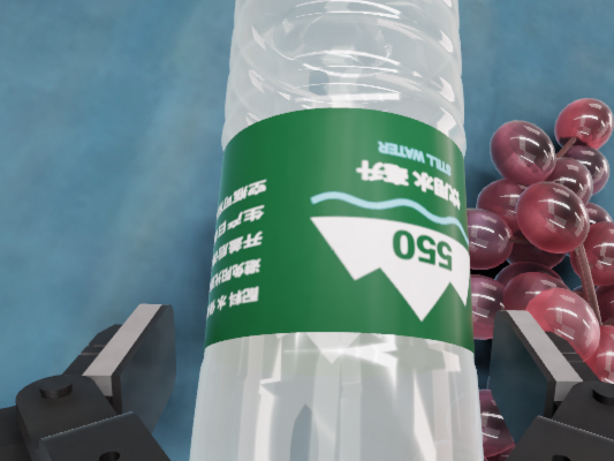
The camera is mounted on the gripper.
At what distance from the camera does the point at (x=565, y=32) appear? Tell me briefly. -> I'd say 25.0 cm.
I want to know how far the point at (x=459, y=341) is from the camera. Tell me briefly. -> 13.0 cm, roughly.
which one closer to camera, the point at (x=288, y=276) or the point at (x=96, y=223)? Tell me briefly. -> Pretty sure it's the point at (x=288, y=276).
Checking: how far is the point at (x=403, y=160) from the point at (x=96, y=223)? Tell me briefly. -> Best guess: 9.2 cm.
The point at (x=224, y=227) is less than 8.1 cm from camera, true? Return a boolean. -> false
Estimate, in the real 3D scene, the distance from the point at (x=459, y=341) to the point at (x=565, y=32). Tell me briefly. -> It comes to 17.6 cm.
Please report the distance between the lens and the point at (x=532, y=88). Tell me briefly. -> Maybe 23.6 cm.
